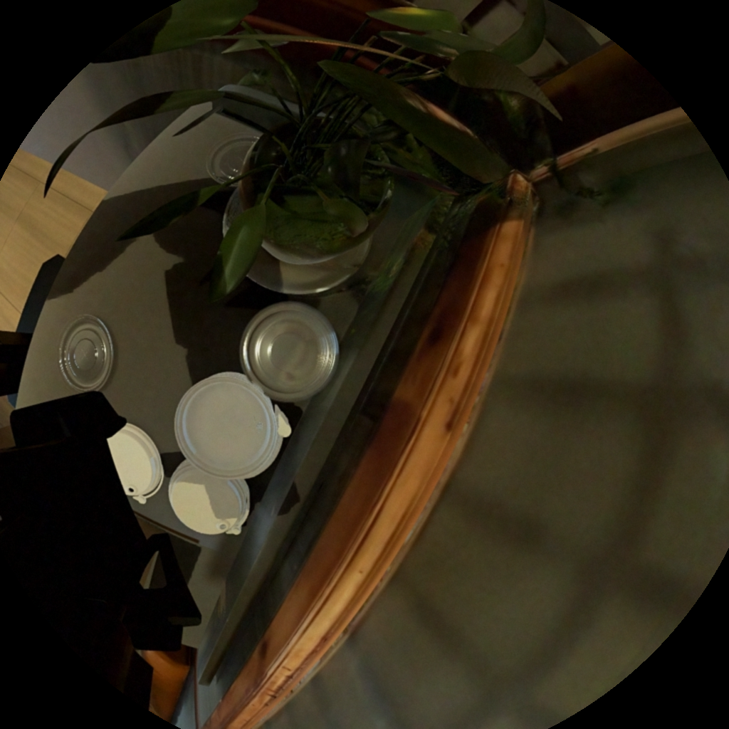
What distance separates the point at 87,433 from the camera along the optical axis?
66 millimetres

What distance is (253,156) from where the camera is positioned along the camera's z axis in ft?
0.53

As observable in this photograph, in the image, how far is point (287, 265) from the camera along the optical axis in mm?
297

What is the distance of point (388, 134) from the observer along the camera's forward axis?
0.13 metres

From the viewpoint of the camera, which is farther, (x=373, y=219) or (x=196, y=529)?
(x=196, y=529)

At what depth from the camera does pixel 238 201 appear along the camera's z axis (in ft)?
0.86

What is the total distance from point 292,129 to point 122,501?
0.28 meters

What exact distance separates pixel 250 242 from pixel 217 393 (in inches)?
5.86

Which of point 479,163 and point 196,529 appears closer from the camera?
point 479,163

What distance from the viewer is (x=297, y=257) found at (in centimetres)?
22.8

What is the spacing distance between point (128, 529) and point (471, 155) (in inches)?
10.24

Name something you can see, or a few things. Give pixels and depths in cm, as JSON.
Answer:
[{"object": "clear lid", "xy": [73, 365], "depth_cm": 20.4}]

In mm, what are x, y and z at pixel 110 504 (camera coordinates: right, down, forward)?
(-97, 54, 67)

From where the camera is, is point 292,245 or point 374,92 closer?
point 374,92

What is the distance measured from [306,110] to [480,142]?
0.344 ft

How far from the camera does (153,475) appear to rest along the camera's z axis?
23.7cm

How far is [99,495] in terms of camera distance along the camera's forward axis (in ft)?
0.20

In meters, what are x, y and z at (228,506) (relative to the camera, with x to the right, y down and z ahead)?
(-0.145, 0.151, 0.248)
